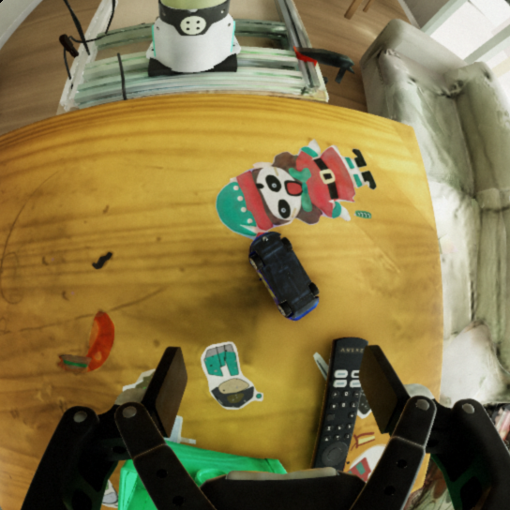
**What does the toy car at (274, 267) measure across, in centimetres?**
3.2

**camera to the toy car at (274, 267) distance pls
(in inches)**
7.8

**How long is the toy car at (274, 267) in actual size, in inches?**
2.8

